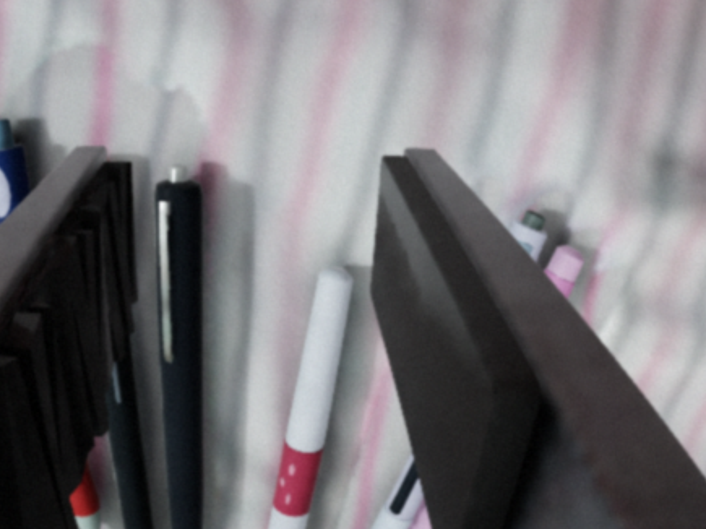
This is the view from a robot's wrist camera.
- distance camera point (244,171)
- 178 mm
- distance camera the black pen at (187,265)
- 171 mm
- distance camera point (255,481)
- 210 mm
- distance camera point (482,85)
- 178 mm
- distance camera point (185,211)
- 167 mm
